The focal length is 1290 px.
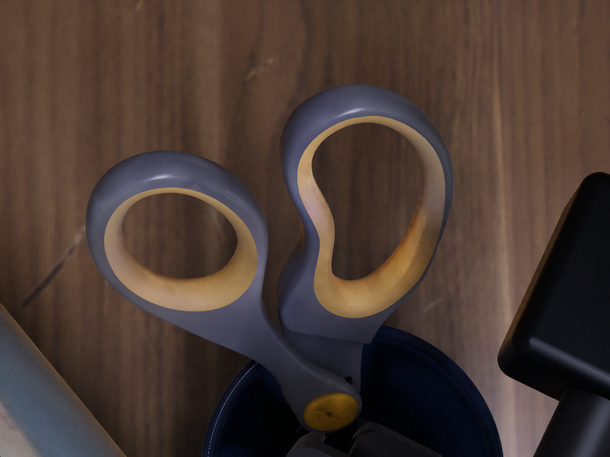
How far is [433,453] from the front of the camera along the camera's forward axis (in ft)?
0.974

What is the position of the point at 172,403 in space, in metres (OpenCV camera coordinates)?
(-0.047, 0.063, 0.463)

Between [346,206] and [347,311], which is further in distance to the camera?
[346,206]

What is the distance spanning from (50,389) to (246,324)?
0.210 feet

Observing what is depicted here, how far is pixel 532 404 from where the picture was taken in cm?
46.2

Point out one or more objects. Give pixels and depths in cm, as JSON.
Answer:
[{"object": "scissors", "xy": [234, 311], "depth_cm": 32.8}]

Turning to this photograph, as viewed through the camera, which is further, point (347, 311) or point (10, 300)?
point (10, 300)

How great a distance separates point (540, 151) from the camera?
1.591ft

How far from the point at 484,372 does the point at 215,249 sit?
10.7cm

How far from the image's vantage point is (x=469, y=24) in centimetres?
49.7

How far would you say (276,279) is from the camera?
1.553 ft

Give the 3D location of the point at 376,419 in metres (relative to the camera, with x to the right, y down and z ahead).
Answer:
(0.025, 0.067, 0.454)

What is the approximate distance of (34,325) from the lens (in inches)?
18.47

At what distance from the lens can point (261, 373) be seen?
1.245ft

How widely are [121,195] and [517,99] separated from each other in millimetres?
234

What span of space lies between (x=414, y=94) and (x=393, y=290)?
0.564ft

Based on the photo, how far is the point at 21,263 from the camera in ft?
1.558
